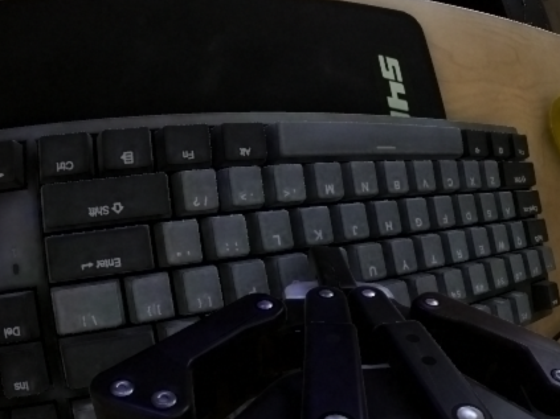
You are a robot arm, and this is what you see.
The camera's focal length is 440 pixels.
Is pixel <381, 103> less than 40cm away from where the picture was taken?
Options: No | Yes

Yes

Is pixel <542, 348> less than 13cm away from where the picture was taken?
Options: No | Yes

Yes

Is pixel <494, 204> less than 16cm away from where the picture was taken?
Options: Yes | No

No

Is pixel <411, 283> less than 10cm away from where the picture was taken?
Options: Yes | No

No

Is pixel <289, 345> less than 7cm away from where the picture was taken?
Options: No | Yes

No

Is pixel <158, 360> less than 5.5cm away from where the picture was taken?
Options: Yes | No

No

